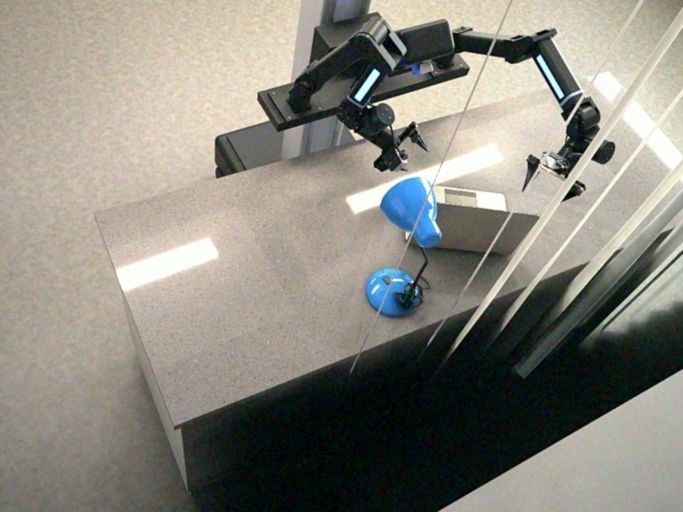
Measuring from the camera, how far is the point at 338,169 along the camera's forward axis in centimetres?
205.0

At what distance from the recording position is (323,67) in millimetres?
1786

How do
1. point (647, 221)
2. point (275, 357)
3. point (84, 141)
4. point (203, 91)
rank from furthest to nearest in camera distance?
point (203, 91)
point (84, 141)
point (647, 221)
point (275, 357)

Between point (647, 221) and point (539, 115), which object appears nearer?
point (647, 221)

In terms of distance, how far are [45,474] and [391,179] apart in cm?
143.7

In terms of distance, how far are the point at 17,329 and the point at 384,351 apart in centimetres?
138.7

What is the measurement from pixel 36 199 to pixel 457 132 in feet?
5.499

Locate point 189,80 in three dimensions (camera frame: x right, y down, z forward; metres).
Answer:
(-0.700, -0.810, 3.238)

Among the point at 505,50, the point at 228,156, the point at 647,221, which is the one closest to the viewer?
the point at 505,50

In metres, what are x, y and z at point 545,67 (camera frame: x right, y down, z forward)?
(0.519, -0.482, 1.789)

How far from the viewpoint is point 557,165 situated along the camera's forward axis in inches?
68.39

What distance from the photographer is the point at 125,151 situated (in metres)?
2.963

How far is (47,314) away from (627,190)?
201.7cm

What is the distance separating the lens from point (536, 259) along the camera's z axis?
6.517 ft

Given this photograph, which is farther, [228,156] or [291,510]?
[228,156]

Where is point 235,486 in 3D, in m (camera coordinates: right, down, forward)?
(-0.347, 0.756, 2.305)

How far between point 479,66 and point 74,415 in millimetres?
2533

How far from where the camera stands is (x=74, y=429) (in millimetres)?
2323

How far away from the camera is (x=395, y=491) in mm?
2377

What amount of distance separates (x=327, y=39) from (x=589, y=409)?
167.8 centimetres

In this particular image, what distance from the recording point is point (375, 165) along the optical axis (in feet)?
6.526

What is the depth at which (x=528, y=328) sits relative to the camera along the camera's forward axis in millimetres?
2436

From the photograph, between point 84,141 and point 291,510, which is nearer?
point 291,510
